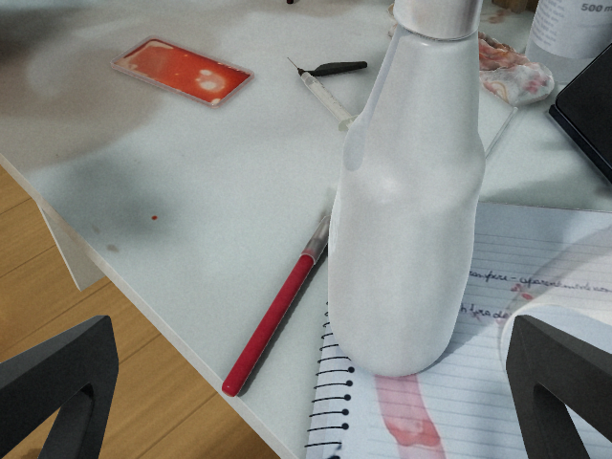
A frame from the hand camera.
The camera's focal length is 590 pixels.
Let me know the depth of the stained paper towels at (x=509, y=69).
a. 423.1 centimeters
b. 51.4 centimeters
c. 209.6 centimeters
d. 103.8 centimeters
b

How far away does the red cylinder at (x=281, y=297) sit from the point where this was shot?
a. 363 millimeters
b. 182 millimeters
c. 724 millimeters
a

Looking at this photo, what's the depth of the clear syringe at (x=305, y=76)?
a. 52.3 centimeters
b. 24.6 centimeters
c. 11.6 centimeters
a

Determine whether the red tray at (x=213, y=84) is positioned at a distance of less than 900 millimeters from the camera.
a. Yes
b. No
a

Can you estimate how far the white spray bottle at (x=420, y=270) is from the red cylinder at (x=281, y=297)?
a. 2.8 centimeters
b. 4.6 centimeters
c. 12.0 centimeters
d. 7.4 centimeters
c

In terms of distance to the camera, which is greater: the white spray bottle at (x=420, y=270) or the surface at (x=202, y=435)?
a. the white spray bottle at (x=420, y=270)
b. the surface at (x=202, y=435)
b

